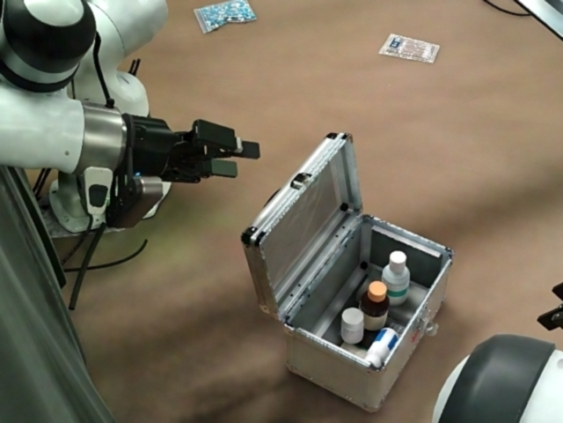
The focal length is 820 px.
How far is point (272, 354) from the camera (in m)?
1.271
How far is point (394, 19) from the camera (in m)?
1.883
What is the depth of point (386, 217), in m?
1.463
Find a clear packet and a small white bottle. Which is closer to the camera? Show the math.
Clear packet: at (415, 46), depth ≈ 179.6 cm
Small white bottle: at (349, 315), depth ≈ 124.1 cm
Depths: 124.1 < 179.6
Answer: small white bottle
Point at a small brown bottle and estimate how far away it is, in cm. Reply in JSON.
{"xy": [371, 321], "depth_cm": 124.9}
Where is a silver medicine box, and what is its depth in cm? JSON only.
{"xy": [275, 264], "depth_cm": 116.7}
